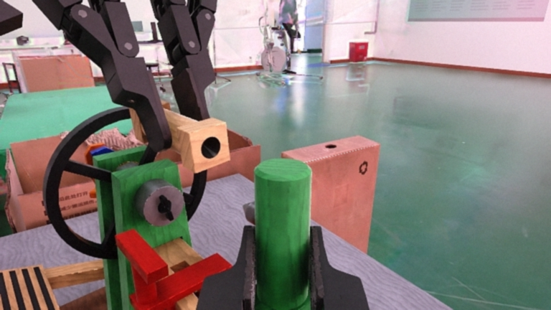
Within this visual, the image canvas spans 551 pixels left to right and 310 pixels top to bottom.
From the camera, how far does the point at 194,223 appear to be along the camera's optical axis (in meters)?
0.485

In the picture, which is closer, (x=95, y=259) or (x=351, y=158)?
(x=95, y=259)

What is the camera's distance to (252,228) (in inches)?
5.48

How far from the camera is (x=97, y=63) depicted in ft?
0.562

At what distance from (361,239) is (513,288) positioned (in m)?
1.354

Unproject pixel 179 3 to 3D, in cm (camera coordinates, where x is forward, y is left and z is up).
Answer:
(18.4, 5.1, 8.0)

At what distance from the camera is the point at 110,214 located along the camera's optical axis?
0.266 m

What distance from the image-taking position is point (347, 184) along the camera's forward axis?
0.586m

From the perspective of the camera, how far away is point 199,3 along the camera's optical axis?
0.667 feet

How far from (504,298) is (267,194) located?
1809mm

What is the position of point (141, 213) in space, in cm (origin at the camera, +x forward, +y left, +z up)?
(22.0, 8.5, -3.7)

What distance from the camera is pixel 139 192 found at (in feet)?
0.735

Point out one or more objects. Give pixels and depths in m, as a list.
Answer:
- flywheel [52,198]: 0.217 m

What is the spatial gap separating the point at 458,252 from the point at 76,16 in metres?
2.039

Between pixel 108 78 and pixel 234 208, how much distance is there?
376 millimetres

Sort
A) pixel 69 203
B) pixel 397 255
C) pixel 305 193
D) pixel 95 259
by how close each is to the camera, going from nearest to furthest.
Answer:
pixel 305 193 → pixel 95 259 → pixel 69 203 → pixel 397 255

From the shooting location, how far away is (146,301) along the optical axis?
0.192 m

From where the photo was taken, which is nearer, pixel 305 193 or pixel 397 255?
pixel 305 193
